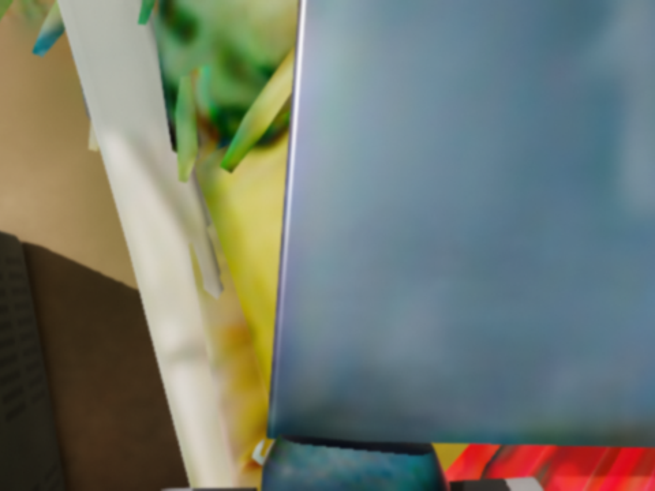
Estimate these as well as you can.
Q: Find the depth of pixel 637,55.
A: Estimated at 7.4 cm.
Q: Find the depth of pixel 511,344.
A: Estimated at 7.5 cm.
Q: Find the depth of pixel 404,311.
A: Estimated at 7.6 cm.
